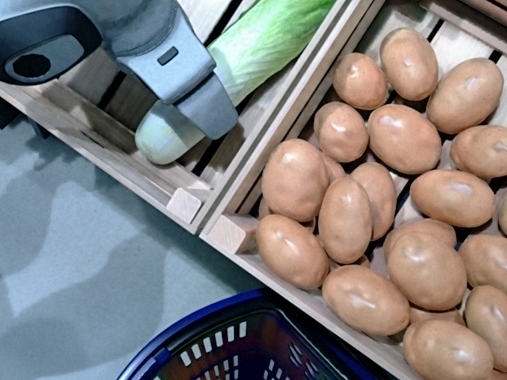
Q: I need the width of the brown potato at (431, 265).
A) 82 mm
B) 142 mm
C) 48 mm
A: A
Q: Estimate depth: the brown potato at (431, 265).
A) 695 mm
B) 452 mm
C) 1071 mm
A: A
